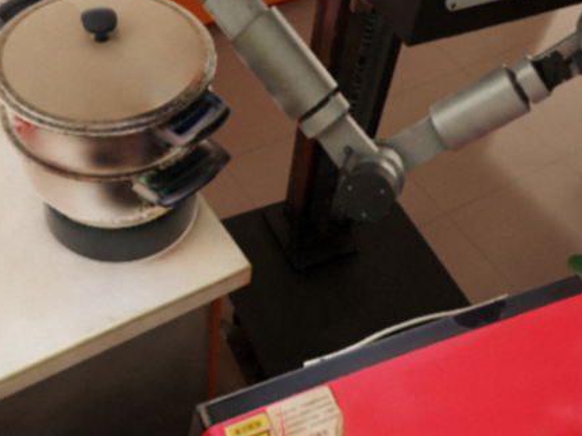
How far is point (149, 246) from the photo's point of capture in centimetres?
108.5

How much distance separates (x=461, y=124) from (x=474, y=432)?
12.80 inches

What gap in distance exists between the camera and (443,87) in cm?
259.1

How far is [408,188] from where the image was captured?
7.461 feet

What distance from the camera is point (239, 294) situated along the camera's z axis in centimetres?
158.9

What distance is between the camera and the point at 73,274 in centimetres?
107.4

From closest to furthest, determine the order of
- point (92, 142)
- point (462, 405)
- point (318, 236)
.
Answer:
point (462, 405) < point (92, 142) < point (318, 236)

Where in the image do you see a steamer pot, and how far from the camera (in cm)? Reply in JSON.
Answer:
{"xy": [138, 201], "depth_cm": 97.0}

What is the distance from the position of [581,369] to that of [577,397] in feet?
0.114

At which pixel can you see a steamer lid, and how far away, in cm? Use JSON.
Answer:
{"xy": [66, 81], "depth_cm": 86.4}

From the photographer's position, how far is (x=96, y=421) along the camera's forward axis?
1.314 m

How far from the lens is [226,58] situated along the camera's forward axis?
2566mm

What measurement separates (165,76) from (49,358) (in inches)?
16.81

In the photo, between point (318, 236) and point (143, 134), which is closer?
point (143, 134)

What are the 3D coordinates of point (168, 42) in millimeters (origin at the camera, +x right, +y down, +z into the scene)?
(-161, -229, 930)

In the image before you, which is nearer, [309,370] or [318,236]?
[309,370]

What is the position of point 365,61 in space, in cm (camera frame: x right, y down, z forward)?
(12.7, -27.2, 125.9)

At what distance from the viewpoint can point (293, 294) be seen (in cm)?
160.5

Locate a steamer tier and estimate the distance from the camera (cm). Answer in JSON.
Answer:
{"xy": [133, 157], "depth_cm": 89.9}

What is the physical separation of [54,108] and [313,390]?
45.8cm
